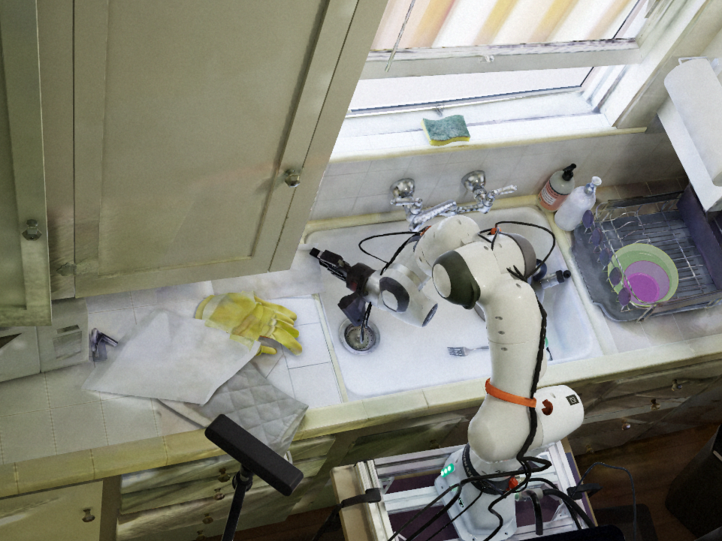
In the real scene, the window sash near (476, 63) and the yellow gloves near (239, 323) are separated by 0.8m, point to point.
The range from the camera to the white sheet near (173, 373) is 2.3m.
From the viewpoint of this photo, the yellow gloves near (239, 323) is 2.4m away.
Weighing the paper towel roll near (707, 93) against the grey dish rack near (603, 244) for camera distance, the nearer is the paper towel roll.
Measured from the camera, the spot at pixel (555, 62) is 2.4m away.
Measured point to point, the spot at pixel (384, 474) and the paper towel roll near (707, 93) are 1.1m apart.
